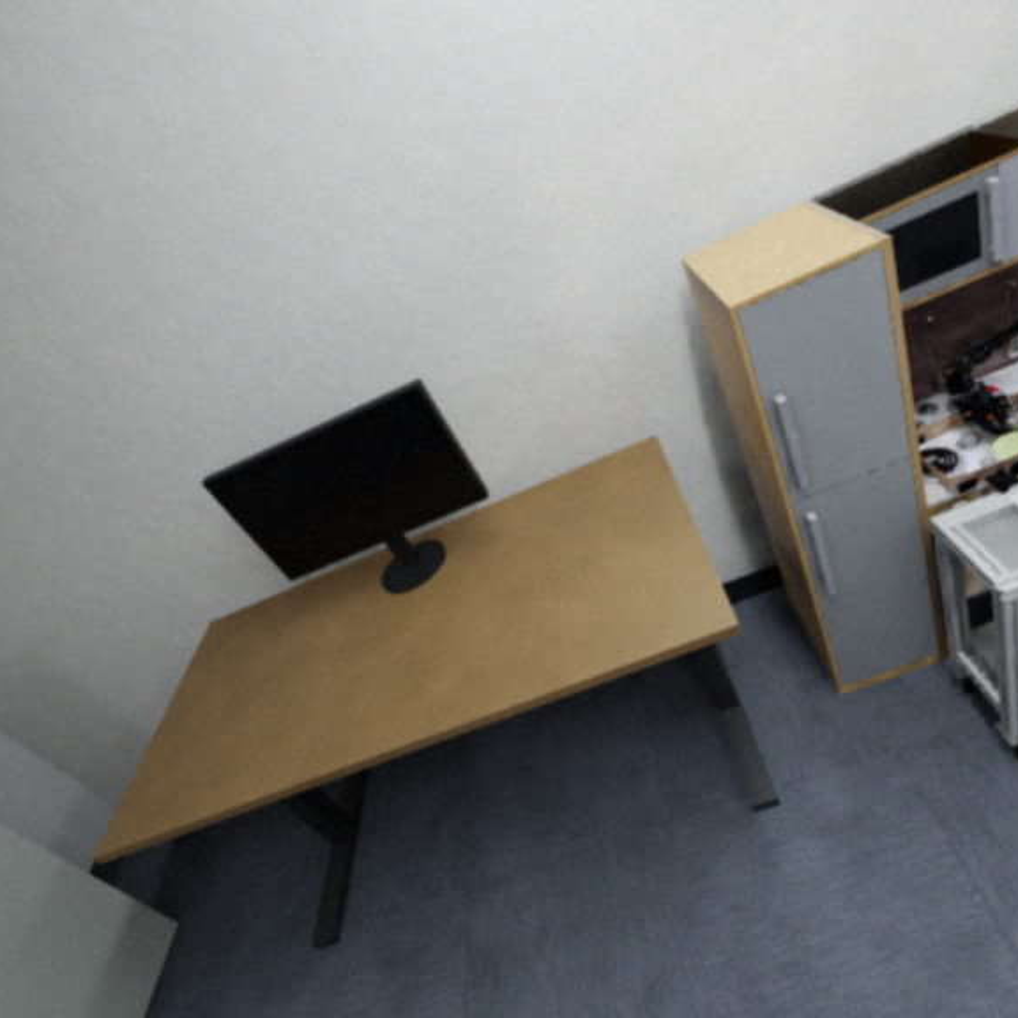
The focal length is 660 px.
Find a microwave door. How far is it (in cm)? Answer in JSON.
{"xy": [967, 235], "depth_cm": 127.3}
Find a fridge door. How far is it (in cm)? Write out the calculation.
Location: (888, 578)
Edges: (814, 589), (924, 558)
Size in pixels = sqrt((924 - 814)**2 + (589 - 558)**2) = 114 px
Physical size ~ 26.3 cm
Distance from the camera = focal length * physical size / size in pixels = 660 * 26.3 / 114 = 152.3 cm
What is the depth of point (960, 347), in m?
1.666
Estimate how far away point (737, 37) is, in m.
1.344
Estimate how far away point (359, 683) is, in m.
1.543
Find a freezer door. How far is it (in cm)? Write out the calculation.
Location: (829, 349)
Edges: (760, 396), (895, 357)
Size in pixels = sqrt((895 - 760)**2 + (396 - 357)**2) = 141 px
Physical size ~ 26.5 cm
Distance from the camera = focal length * physical size / size in pixels = 660 * 26.5 / 141 = 124.0 cm
